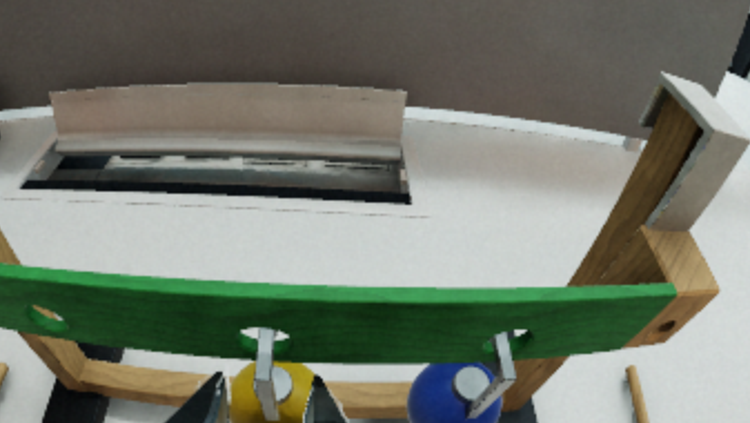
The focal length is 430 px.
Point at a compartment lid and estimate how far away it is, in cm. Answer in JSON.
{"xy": [132, 110], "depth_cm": 39.5}
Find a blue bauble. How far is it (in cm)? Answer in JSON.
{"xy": [472, 399], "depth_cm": 11.8}
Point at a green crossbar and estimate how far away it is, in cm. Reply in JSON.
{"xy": [397, 335], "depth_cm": 9.6}
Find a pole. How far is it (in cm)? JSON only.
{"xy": [633, 384], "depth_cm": 20.9}
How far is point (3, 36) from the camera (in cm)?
36.1
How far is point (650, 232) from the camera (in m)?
0.100
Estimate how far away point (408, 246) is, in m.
0.309
